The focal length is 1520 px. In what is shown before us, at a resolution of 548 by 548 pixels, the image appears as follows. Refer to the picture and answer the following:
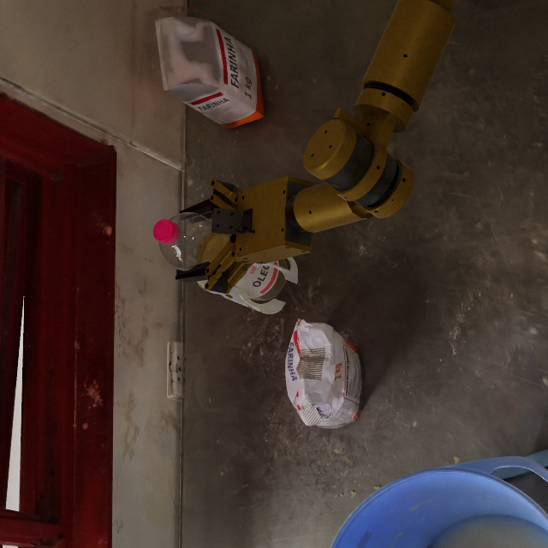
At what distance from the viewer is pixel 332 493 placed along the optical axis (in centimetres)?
196.4

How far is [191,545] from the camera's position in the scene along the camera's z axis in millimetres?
2043

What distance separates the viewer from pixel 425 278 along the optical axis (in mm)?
1972

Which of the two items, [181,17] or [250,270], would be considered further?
[181,17]

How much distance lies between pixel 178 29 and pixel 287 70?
0.181m

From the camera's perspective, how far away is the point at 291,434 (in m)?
2.011

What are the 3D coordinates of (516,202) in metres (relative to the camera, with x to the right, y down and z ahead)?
(0.309, -0.091, 1.938)

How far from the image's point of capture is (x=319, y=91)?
211.4cm

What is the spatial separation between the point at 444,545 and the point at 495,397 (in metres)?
0.193

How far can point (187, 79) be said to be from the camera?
2.027 metres

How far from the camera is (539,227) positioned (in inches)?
75.43

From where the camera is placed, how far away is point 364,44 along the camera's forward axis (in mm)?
2097

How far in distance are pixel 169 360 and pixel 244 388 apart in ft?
0.396

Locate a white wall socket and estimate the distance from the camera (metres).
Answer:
[176, 374], 2.103 metres

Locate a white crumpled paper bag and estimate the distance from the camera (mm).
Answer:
[320, 380], 1884 mm

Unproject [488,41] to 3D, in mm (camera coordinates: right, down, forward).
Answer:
(283, -307, 2009)

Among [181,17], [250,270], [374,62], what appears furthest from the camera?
[181,17]

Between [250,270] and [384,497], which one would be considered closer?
[384,497]

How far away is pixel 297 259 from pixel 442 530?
16.97 inches
